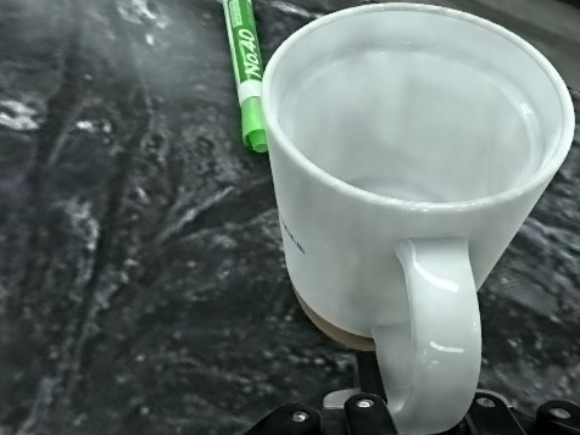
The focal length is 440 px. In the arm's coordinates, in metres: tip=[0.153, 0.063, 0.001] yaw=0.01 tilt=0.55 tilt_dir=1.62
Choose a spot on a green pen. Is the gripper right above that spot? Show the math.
Green pen: at (246, 71)
Going straight down, the gripper lands at: (382, 384)
Gap right in the image: about -0.071 m
Gap up in the image: about 0.172 m
Image right, in the arm's axes = (cos(yaw), sin(yaw)) = (cos(0.01), sin(0.01)) = (1.000, 0.010)
Image up, in the arm's axes = (-sin(yaw), cos(yaw)) = (-0.010, 1.000)
Move = gap right * image right + gap up * image up = -0.071 * (1.000, 0.010) + 0.172 * (-0.010, 1.000) = (-0.073, 0.171) m
New position = tip + move = (0.153, 0.063) + (-0.073, 0.171) = (0.080, 0.234) m
Length of the move = sqrt((-0.073)^2 + 0.171^2) = 0.186 m
Lined up (within 0.02 m)? 0.186 >= 0.02, so no
